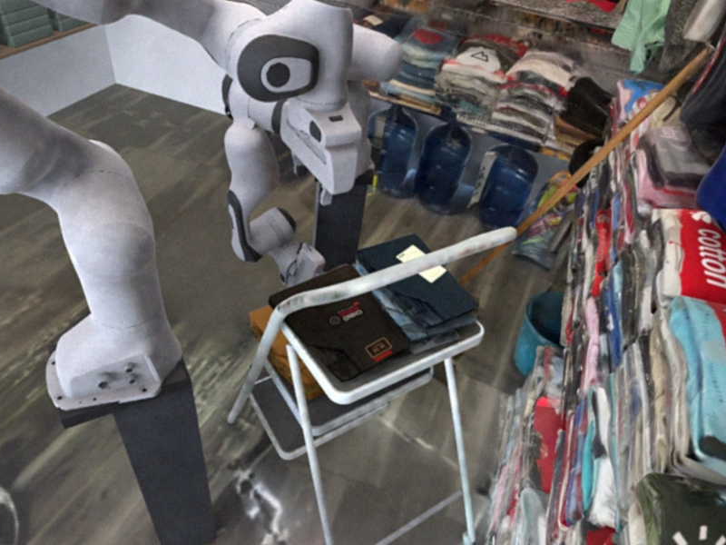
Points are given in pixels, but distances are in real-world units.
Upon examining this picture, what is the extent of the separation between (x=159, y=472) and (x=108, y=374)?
356 millimetres

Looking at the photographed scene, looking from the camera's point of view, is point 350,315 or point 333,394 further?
point 350,315

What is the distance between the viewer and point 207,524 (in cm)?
133.3

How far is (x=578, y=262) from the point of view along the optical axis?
5.138 ft

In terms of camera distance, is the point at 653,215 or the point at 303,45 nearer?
the point at 303,45

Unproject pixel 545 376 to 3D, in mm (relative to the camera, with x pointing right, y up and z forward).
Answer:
(537, -307, 1512)

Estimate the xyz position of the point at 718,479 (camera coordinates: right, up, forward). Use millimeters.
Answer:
(426, -249, 620)

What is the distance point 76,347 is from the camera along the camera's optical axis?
2.672 feet

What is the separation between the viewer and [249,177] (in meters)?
1.158

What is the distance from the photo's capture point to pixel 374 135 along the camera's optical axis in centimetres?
273.0

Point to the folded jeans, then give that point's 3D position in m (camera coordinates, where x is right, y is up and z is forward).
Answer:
(403, 320), at (0.084, -0.101, 1.079)

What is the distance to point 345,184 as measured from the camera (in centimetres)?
77.3

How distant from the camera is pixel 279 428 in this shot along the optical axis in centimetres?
145.6

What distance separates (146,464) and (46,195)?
2.002 feet

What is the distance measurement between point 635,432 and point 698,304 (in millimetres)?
211

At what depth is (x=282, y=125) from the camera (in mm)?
870

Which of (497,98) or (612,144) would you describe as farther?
(497,98)

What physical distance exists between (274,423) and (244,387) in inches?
7.61
